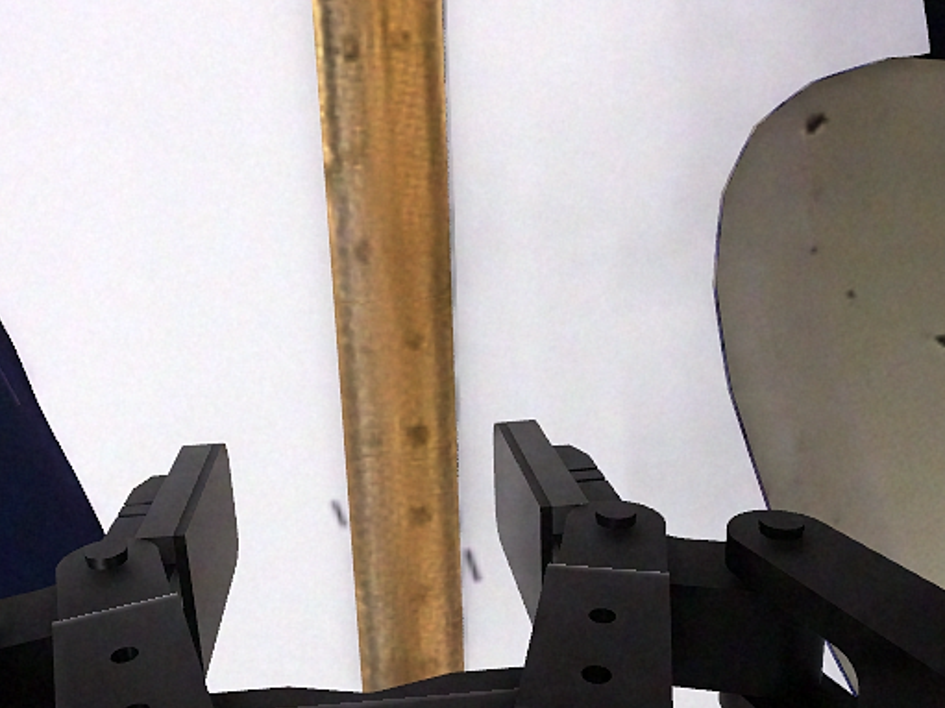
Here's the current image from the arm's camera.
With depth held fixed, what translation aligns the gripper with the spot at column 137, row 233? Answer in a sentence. Slide 6 centimetres left and 3 centimetres up.
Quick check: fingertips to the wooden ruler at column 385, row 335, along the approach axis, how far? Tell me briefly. 9 centimetres in the pointing direction.
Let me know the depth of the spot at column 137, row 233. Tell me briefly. Roughly 23 centimetres from the viewpoint.
